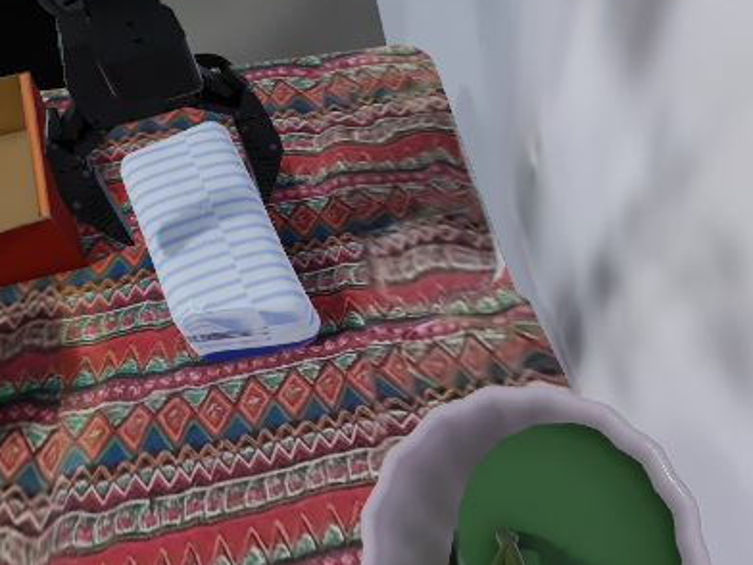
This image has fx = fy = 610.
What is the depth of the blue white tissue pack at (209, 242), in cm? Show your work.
Real size ≈ 23.5 cm
Edges: (159, 140), (264, 355)
Apparent size = √((264 - 159)² + (355 - 140)²) = 239 px
Depth = focal length × real size / apparent size = 610 × 23.5 / 239 = 60.0 cm
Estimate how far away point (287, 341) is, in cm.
56.1
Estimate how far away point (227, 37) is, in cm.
192.3
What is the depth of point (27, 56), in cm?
101.8
